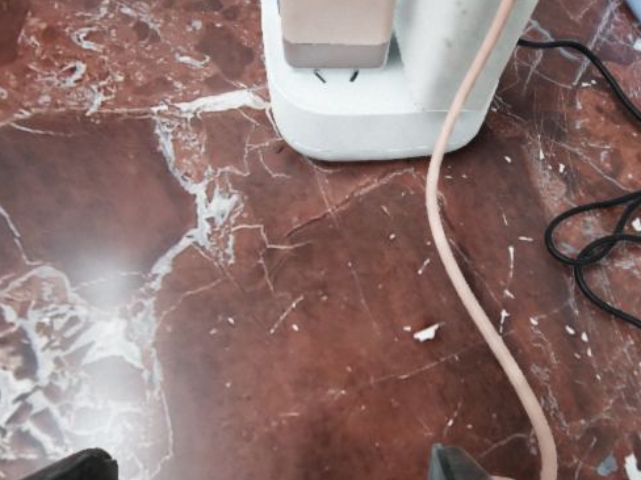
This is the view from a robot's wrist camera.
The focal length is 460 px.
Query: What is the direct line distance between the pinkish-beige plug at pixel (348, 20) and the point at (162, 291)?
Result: Around 12.0 centimeters.
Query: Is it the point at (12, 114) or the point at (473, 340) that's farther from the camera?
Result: The point at (12, 114).
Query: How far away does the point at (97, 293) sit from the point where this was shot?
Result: Around 17.8 centimeters.
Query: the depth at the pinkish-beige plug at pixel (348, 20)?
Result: Around 16.9 centimeters.
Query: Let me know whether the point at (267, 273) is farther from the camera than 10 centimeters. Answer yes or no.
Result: Yes.
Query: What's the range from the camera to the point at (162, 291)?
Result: Around 17.8 centimeters.
